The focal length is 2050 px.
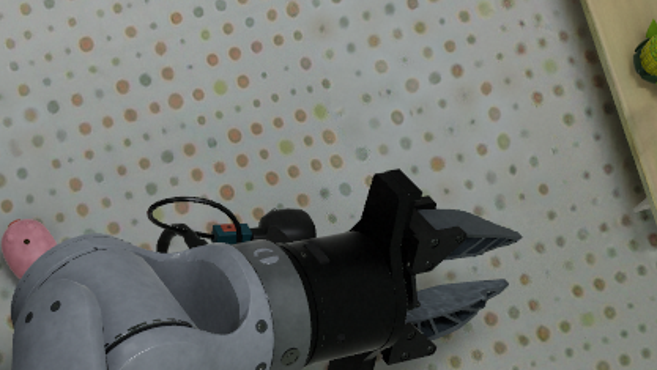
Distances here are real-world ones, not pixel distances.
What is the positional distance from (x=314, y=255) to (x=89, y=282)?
0.129 meters

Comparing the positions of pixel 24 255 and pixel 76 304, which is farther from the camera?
pixel 24 255

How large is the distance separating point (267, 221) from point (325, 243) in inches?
2.35

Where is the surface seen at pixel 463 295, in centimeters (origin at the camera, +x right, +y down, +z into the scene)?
(7.7, 6.3, 117.8)

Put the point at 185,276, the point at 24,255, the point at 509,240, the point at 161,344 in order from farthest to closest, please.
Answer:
the point at 24,255 > the point at 509,240 > the point at 185,276 > the point at 161,344

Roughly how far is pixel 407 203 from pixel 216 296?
4.45 inches

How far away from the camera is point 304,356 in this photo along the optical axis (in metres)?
1.072

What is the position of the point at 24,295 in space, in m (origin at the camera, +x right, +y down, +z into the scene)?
(-0.155, 0.056, 1.045)

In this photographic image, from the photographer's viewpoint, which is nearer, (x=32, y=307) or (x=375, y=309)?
(x=32, y=307)

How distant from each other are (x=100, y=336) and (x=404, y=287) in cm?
18.9

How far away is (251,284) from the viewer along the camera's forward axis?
105.0 centimetres

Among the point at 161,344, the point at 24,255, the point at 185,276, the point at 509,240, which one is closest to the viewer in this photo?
the point at 161,344

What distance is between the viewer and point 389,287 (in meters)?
1.102

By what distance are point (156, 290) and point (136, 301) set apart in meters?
0.019

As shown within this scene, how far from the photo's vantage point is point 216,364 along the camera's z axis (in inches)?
40.50

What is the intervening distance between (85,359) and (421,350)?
0.244 m

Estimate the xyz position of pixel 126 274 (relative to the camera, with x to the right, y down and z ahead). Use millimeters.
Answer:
(-102, 45, 1034)

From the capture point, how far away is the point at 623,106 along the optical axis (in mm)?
1271

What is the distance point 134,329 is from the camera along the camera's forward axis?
3.283ft

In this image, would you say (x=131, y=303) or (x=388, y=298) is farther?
(x=388, y=298)

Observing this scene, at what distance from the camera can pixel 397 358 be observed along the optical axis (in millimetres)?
1152

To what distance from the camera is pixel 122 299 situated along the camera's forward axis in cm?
101.7

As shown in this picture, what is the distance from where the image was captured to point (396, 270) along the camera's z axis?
110.4cm
